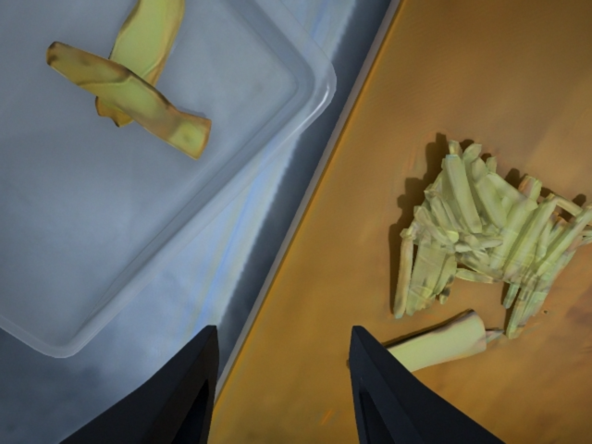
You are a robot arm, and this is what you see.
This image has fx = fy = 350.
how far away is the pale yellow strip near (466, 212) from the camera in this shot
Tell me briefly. 16.0 cm from the camera.
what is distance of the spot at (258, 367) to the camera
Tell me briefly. That's 21.2 cm.
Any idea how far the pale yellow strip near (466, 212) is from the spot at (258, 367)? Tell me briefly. It's about 14.6 cm.
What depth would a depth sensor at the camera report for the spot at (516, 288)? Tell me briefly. About 18.6 cm.
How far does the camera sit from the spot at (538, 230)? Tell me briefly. About 17.0 cm.
